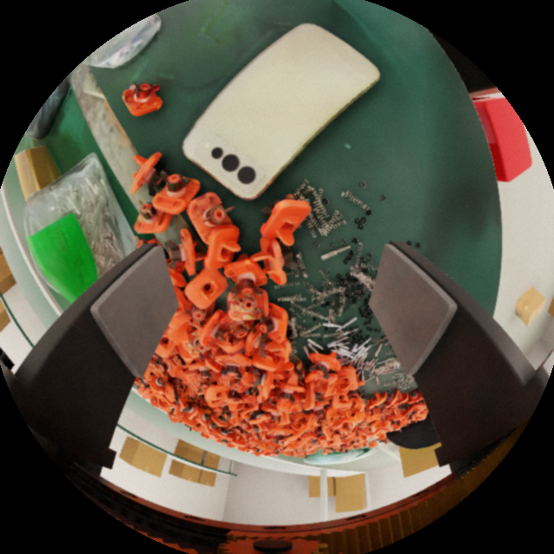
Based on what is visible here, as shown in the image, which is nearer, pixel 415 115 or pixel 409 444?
pixel 415 115

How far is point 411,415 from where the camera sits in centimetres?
26.1

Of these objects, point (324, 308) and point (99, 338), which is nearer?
point (99, 338)

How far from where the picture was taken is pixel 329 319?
18.7 centimetres

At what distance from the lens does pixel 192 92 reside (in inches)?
3.85

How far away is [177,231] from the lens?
0.157 meters

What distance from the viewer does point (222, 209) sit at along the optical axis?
0.419ft

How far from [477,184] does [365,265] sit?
150 mm

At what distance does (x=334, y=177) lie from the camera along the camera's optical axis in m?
0.129

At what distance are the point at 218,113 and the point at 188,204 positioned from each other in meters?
0.070

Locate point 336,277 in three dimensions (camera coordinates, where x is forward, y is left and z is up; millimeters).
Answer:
(167, -51, 0)

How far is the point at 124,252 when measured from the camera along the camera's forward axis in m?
0.169

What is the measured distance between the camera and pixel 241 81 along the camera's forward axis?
0.290 feet

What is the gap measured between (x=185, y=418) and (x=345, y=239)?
36.7cm

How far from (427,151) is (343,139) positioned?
0.074 metres

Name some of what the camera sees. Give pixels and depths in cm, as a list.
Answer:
- cream phone (293, 72): 8.3 cm

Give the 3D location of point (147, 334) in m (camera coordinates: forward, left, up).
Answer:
(0.051, 0.040, -0.018)

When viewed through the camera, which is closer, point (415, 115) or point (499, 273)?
point (415, 115)
